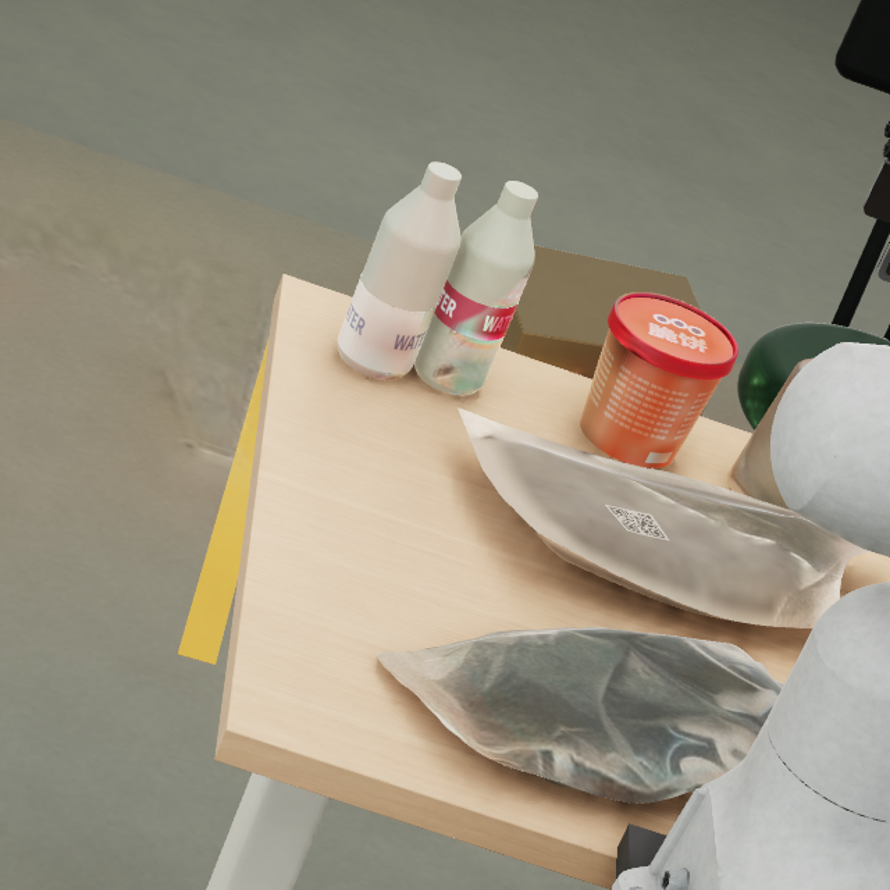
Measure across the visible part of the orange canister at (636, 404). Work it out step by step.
Physical span ~ 8.4 cm
Edges: (591, 384), (692, 429)
Span in the image = sqrt((692 - 591)**2 + (429 - 384)**2) = 111 px
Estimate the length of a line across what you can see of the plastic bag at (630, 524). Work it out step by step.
Physical span ~ 26.5 cm
Edges: (486, 476), (839, 594)
Span in the image = sqrt((839 - 486)**2 + (594 - 476)**2) = 372 px
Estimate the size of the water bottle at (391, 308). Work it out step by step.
Physical span ~ 14.6 cm
Edges: (366, 375), (433, 200)
Span in the image = sqrt((433 - 366)**2 + (375 - 200)**2) = 187 px
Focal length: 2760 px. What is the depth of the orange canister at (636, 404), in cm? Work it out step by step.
Distance = focal length * physical span / span in the image = 2760 * 8.4 / 111 = 208.9 cm
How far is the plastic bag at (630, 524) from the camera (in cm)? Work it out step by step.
Distance = focal length * physical span / span in the image = 2760 * 26.5 / 372 = 196.6 cm
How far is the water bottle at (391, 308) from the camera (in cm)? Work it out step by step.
Distance = focal length * physical span / span in the image = 2760 * 14.6 / 187 = 215.5 cm
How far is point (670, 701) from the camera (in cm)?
176.7
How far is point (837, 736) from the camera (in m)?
1.505
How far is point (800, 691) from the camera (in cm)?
152.7
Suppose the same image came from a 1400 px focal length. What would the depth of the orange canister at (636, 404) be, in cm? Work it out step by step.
Distance = focal length * physical span / span in the image = 1400 * 8.4 / 111 = 105.9 cm
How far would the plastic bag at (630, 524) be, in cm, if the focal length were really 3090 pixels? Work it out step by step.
Distance = focal length * physical span / span in the image = 3090 * 26.5 / 372 = 220.1 cm
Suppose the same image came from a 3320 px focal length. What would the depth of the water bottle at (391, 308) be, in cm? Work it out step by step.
Distance = focal length * physical span / span in the image = 3320 * 14.6 / 187 = 259.2 cm
